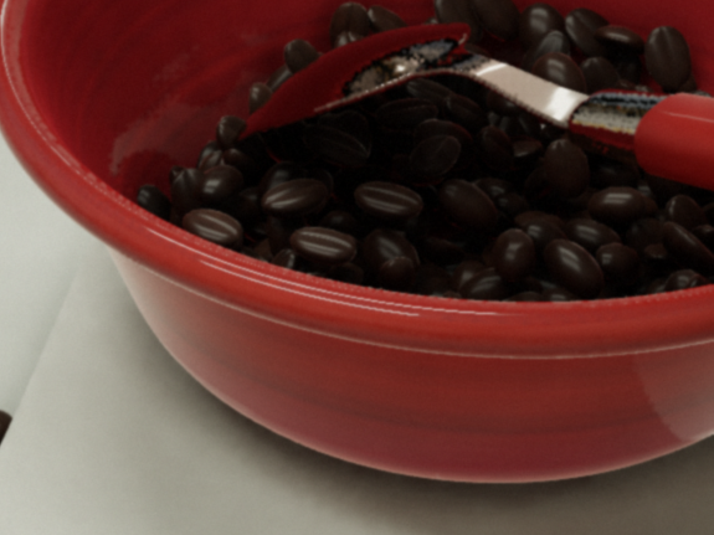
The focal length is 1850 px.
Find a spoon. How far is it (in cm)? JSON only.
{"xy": [330, 82], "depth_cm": 31.4}
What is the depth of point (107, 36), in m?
0.33
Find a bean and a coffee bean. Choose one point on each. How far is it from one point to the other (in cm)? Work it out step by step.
Bean: at (473, 200), depth ≈ 32.5 cm
Coffee bean: at (395, 114), depth ≈ 33.8 cm
Gap in the image plane ≈ 2.1 cm
Depth gap = 33.8 - 32.5 = 1.3 cm
Distance = √(gap in the image plane² + depth gap²) = √(2.1² + 1.3²) = 2.5 cm
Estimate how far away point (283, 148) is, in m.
0.35
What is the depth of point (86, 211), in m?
0.26
